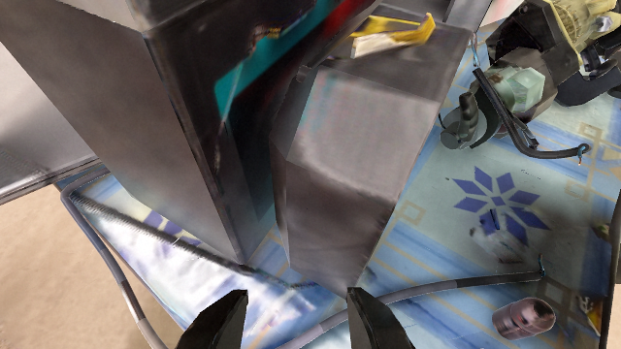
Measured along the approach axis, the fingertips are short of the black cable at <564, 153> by 14 centimeters.
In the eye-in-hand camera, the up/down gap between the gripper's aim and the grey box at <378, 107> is 6 centimeters up.
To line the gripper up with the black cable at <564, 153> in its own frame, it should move 20 centimeters right and 1 centimeter up.
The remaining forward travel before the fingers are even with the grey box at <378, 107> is 2 centimeters.
